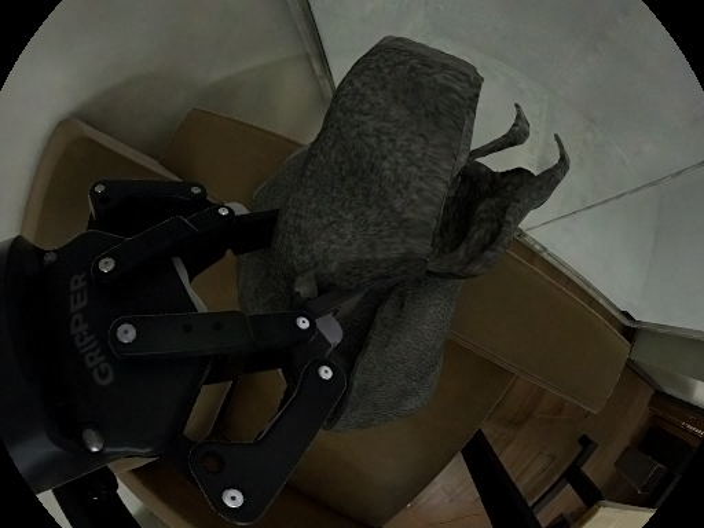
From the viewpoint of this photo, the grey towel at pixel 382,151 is 4 in away.
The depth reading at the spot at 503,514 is 13 in.
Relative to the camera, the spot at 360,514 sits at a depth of 18 in.
